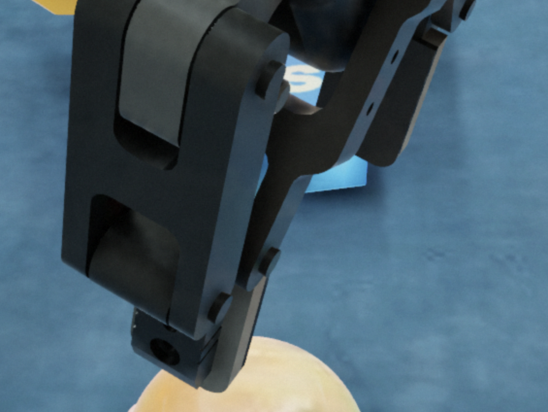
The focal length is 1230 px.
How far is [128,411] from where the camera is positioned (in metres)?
0.388

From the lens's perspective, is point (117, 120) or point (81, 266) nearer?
point (117, 120)

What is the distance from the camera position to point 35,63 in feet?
1.743

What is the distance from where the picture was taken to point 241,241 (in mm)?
180

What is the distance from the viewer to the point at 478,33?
547 mm

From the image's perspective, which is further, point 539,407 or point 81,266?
point 539,407

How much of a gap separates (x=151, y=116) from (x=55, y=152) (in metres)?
0.339

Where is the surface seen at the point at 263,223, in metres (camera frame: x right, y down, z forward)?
(-0.002, 0.003, 0.194)

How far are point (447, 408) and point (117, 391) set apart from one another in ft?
0.348

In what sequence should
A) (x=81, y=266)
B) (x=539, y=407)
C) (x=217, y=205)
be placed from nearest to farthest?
(x=217, y=205) < (x=81, y=266) < (x=539, y=407)

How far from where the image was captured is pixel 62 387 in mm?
399

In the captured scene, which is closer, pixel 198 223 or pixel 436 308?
pixel 198 223

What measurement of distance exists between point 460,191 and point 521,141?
0.041 meters

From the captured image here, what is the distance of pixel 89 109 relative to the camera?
0.161 m

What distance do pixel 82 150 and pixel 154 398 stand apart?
184mm

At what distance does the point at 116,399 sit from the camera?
395 mm

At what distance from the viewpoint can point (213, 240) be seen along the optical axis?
0.165 m

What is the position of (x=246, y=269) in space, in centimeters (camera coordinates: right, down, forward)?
(-0.4, 1.0, 19.6)

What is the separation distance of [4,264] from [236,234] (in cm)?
28.1

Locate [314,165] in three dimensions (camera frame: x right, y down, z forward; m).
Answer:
(0.006, -0.006, 0.190)

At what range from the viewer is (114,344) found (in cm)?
41.2

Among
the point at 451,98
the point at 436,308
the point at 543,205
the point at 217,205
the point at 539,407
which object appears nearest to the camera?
the point at 217,205
